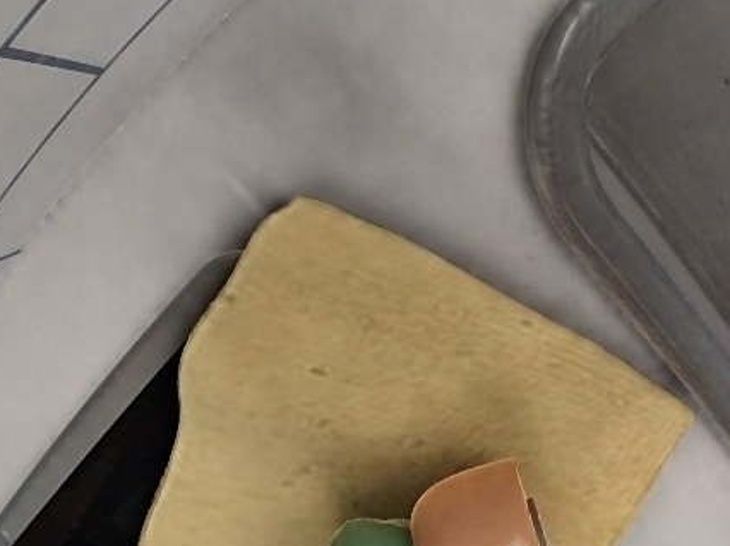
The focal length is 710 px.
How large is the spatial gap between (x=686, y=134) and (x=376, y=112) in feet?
0.395

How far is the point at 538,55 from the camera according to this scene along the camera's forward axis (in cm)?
14.5

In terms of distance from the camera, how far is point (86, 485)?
16.1cm

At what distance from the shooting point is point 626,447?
0.509 ft

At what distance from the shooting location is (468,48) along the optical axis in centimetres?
14.8

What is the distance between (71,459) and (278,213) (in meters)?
0.079

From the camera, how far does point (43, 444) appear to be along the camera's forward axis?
16.3 cm

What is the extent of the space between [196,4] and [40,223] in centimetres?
6.4

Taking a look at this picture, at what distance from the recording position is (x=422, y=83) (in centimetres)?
14.9

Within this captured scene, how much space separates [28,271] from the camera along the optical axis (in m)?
0.155

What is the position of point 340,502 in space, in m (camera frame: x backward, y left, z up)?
(-0.156, 0.006, -0.052)

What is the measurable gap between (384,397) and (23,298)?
0.089m

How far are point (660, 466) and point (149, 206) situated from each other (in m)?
0.134

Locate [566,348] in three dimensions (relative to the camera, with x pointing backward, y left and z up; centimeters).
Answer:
(-15.2, -4.5, -1.6)

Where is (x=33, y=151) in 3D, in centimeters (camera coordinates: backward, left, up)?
(-11.4, 5.7, 2.2)

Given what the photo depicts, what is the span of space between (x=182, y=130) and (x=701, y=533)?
0.559 ft

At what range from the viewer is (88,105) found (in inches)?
4.73

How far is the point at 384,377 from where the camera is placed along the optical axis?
151mm
